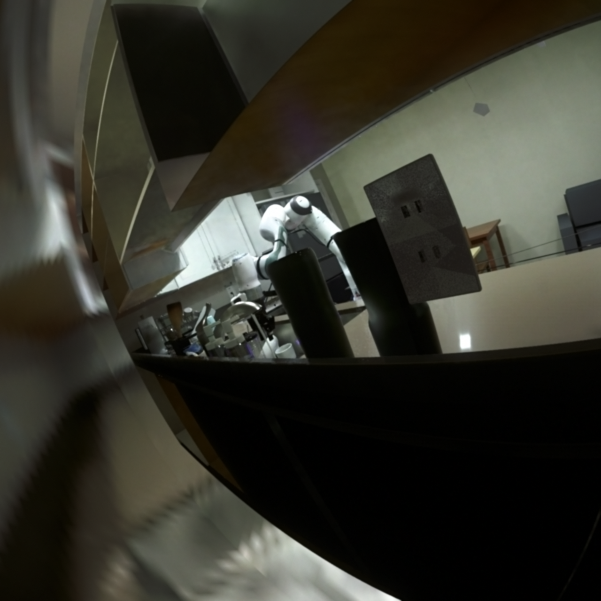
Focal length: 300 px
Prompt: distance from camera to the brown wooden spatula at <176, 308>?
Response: ~1356 mm

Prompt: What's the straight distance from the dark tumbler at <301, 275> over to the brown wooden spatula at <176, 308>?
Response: ~1008 mm

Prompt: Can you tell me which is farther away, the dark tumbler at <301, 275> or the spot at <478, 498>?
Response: the dark tumbler at <301, 275>

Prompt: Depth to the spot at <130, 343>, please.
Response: ~2501 mm

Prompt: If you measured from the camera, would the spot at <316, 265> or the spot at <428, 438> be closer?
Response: the spot at <428, 438>

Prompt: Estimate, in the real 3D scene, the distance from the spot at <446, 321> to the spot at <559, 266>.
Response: ~341 mm

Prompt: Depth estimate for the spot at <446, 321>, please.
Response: ~602 mm

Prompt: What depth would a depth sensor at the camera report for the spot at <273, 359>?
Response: ~525 mm

